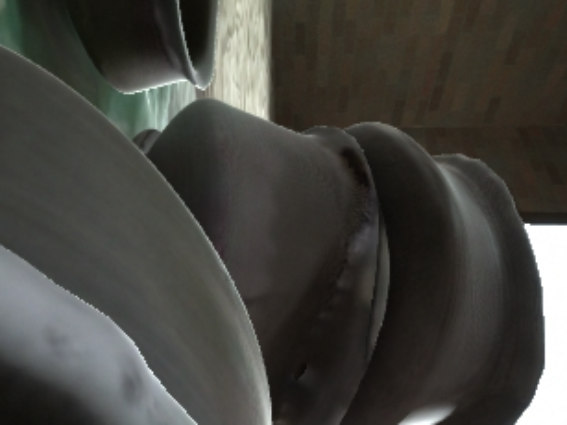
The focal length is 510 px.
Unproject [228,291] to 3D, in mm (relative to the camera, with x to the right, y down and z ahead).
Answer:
(-12, 17, 106)

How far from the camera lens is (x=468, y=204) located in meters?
0.27

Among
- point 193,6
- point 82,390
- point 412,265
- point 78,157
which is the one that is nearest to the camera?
point 82,390

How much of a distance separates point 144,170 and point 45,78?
0.083 feet

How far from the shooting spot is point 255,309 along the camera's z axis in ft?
0.66

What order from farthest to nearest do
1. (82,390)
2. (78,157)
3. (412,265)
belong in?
(412,265) > (78,157) > (82,390)

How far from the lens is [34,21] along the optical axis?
1.173 ft

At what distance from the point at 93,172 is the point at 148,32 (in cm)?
33.1

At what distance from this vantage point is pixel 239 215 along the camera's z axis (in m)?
0.20

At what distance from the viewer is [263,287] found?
0.20m

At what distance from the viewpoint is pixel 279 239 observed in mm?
209

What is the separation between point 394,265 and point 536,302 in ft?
0.27

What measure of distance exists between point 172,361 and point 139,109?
21.37 inches

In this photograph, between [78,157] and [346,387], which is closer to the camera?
[78,157]

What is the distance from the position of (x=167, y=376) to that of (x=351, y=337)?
0.550 feet

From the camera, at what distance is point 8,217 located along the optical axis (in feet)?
0.21

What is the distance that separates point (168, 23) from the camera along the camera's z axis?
0.37 metres

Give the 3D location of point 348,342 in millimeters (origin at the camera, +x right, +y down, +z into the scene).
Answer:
(27, 57, 225)

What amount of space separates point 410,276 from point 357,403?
67mm

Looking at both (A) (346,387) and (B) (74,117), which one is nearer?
(B) (74,117)

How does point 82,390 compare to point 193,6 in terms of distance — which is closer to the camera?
point 82,390

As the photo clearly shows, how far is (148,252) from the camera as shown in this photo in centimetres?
8.0

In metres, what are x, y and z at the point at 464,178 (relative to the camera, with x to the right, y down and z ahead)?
(0.100, -0.019, 0.303)
